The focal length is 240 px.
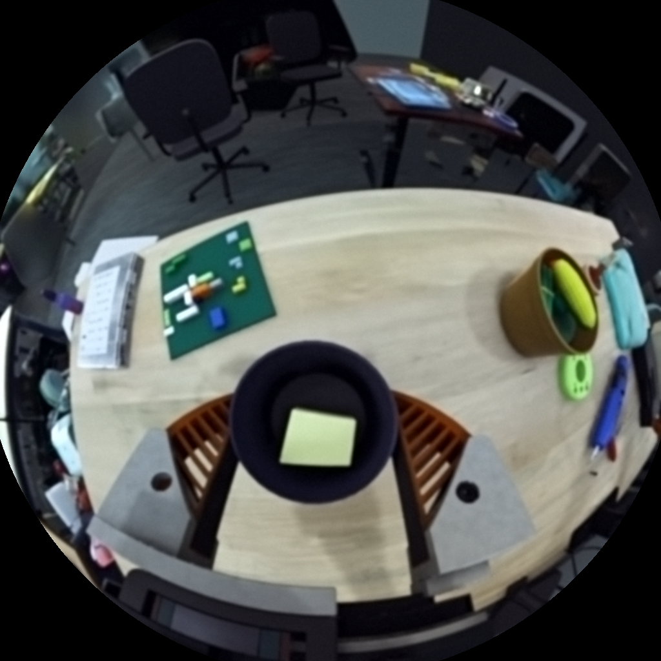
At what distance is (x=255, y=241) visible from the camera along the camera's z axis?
1.001ft

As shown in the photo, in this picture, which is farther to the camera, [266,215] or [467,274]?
[266,215]

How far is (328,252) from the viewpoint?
0.297m

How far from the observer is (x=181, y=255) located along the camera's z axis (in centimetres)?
29.2

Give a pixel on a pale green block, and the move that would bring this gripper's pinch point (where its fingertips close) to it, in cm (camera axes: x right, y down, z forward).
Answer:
[302, 442], offset (-0.5, 0.3, -3.1)

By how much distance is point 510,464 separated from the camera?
0.729 ft

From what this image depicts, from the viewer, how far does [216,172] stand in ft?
4.318

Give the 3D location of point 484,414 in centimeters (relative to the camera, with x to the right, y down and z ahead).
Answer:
(19.1, 10.3, 24.2)

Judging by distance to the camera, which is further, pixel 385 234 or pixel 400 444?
pixel 385 234

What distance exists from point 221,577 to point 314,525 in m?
0.260

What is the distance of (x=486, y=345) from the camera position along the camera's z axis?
10.31 inches

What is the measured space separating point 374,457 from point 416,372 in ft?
0.577

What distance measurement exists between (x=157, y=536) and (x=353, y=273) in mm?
294

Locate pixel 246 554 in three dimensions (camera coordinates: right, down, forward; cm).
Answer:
(-11.1, 29.8, 20.6)

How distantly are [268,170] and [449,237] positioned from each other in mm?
1630

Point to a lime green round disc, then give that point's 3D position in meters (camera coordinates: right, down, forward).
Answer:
(578, 390), at (0.382, 0.092, 0.218)

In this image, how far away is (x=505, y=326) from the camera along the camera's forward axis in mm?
258

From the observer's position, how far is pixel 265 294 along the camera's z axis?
0.925ft

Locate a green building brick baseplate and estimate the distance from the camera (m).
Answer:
(208,302), 0.283 m

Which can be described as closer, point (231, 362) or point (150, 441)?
point (150, 441)

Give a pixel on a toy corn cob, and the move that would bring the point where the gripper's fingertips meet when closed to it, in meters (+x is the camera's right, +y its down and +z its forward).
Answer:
(574, 295), offset (0.273, -0.084, 0.033)

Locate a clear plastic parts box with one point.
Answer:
[117, 304]
